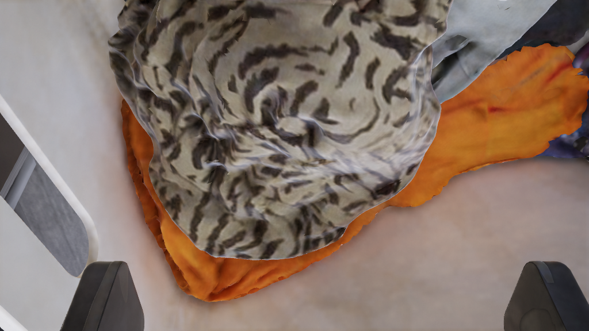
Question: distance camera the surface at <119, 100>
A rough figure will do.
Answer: about 29 cm

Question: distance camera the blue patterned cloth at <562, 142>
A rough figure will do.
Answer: about 33 cm

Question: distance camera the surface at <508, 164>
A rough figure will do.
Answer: about 34 cm

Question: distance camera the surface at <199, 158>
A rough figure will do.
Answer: about 24 cm

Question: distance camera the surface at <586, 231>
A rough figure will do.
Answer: about 29 cm

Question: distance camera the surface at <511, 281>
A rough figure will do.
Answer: about 28 cm

